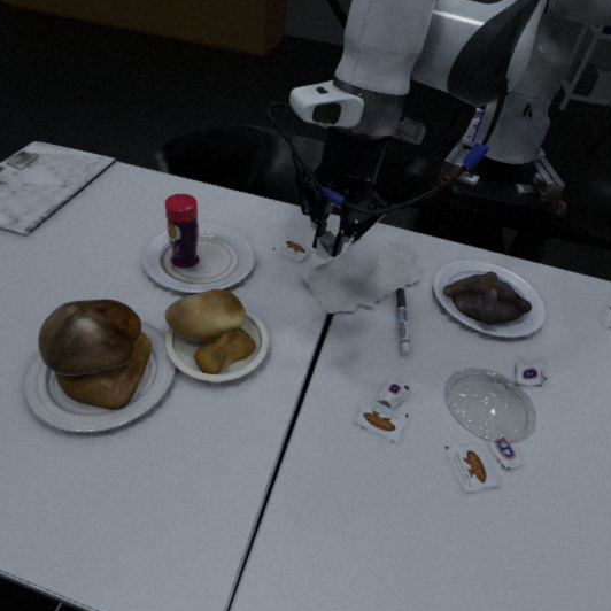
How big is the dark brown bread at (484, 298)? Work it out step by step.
Actual size ≈ 10.7 cm
Edges: (462, 279), (512, 321)
Size in pixels = √((512 - 462)² + (321 - 279)²) = 65 px
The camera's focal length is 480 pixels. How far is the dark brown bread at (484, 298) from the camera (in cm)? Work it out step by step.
Distance from the camera = focal length · actual size / size in pixels = 480 · 10.7 / 65 = 79.0 cm
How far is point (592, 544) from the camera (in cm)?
54.3
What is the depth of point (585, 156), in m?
1.28
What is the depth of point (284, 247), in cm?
88.2
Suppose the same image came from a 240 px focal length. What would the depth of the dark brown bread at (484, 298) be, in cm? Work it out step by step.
Distance from the camera = focal length · actual size / size in pixels = 240 · 10.7 / 65 = 39.5 cm
